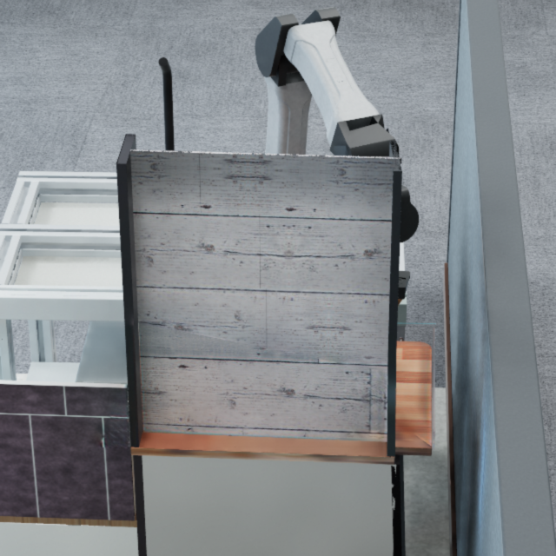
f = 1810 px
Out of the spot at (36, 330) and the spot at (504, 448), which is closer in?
spot at (504, 448)
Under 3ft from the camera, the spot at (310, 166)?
nope
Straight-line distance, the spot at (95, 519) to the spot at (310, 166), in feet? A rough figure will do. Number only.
2
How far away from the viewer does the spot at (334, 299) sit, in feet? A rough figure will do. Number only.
8
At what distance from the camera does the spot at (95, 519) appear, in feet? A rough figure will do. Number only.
8
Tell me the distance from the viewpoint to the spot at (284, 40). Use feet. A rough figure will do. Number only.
8
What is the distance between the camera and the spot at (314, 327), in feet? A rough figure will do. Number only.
8
